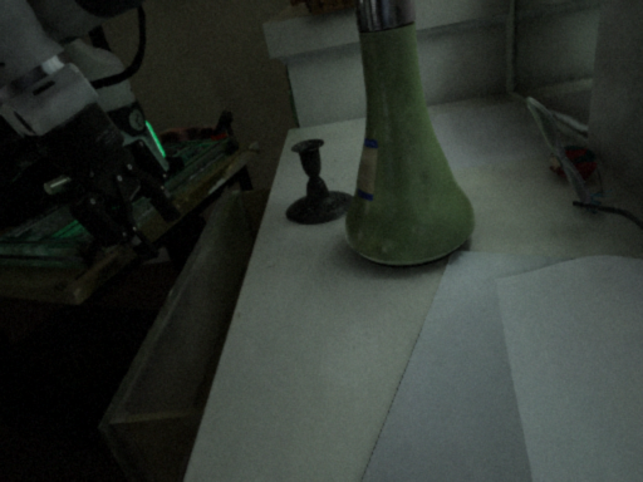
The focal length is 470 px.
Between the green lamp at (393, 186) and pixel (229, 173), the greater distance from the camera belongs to pixel (229, 173).
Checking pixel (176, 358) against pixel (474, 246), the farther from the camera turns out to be pixel (176, 358).
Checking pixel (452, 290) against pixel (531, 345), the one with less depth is pixel (531, 345).
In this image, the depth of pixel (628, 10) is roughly 502 millimetres.
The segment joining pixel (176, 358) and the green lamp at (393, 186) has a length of 402 millimetres.
